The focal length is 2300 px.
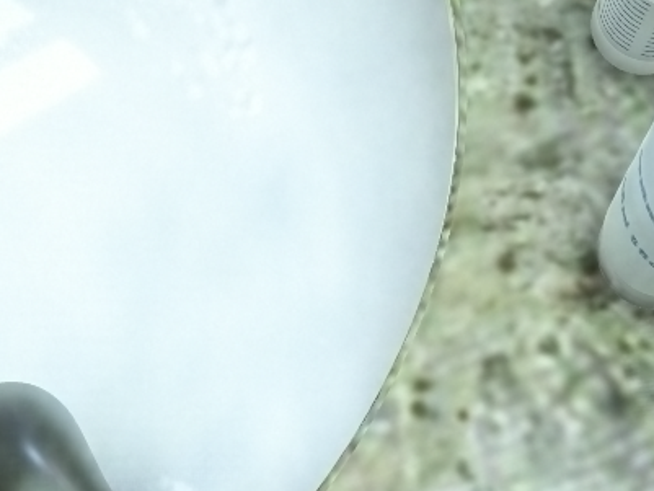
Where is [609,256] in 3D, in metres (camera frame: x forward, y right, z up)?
(0.669, 0.082, -0.003)

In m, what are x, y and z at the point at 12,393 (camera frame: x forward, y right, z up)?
(0.616, -0.083, -0.039)

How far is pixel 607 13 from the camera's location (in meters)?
0.678

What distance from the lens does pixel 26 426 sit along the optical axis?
605mm

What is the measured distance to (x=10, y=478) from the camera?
1.956 feet

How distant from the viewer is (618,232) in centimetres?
65.1

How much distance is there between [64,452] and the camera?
0.602m

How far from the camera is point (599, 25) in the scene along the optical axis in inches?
27.26

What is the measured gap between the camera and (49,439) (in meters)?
0.603

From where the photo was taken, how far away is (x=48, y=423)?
60.8cm

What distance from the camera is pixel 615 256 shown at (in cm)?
66.2
